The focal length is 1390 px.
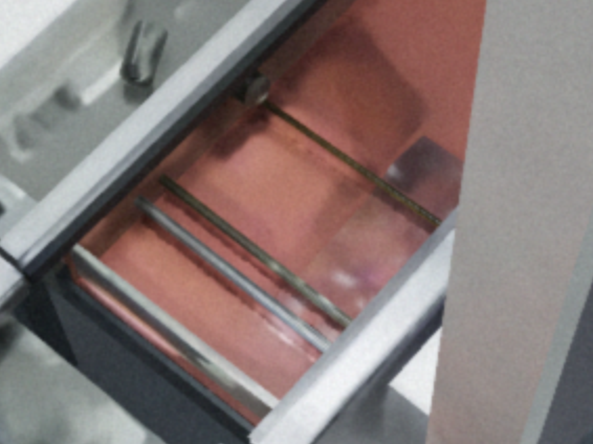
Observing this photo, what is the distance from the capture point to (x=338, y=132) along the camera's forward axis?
1886 mm

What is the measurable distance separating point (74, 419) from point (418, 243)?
0.495m

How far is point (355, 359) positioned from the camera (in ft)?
5.070

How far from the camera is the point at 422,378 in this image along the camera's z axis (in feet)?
5.084

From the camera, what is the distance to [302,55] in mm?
1951

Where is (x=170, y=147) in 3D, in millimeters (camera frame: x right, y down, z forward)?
(-155, -92, 1706)

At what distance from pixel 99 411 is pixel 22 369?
11.2cm

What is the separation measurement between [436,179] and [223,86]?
1.040 ft

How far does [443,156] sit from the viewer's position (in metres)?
1.855

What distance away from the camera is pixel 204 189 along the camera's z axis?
1.850 m

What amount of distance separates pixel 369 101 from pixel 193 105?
0.975ft

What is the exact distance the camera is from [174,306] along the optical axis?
1.766 metres

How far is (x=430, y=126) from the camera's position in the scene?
6.189ft

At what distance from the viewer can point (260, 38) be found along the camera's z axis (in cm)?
178.6

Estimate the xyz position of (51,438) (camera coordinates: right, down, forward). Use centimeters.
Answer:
(-28.7, 25.4, 161.1)

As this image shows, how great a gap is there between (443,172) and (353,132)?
0.136 m

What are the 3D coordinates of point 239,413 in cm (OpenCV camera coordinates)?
(-6.9, 23.4, 169.5)

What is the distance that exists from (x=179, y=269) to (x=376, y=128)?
0.334m
